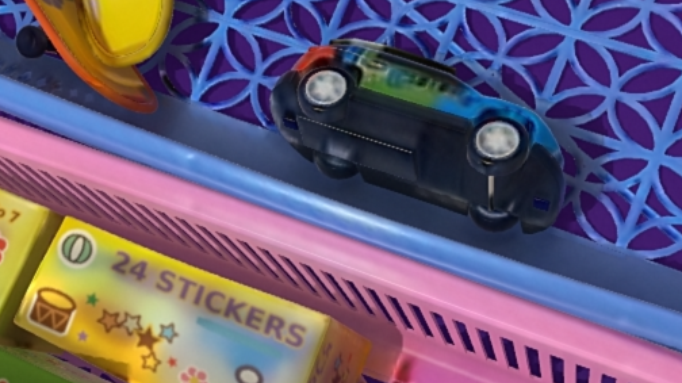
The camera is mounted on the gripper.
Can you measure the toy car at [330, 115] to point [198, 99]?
0.05 m.
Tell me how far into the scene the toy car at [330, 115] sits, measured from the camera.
0.22 m.
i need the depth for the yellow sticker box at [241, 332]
0.21 m.
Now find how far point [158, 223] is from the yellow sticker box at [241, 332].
0.04 m.
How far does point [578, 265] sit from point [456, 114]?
0.05 m.
